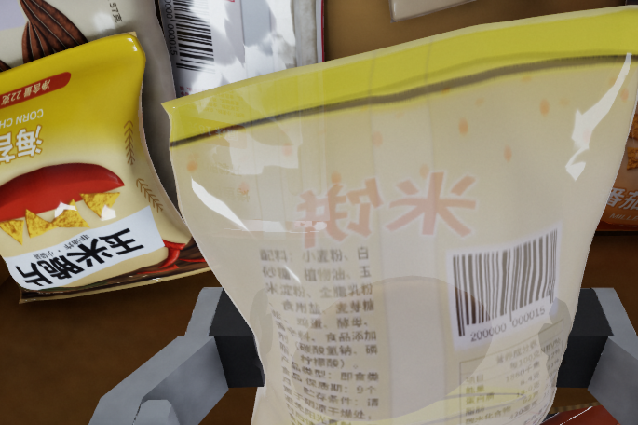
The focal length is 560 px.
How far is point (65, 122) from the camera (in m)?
0.182
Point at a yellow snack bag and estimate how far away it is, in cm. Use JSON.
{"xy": [57, 131], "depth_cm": 18.2}
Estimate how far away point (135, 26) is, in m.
0.193
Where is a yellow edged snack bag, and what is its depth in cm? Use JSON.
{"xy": [459, 299], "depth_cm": 10.6}
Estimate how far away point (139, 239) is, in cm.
19.7
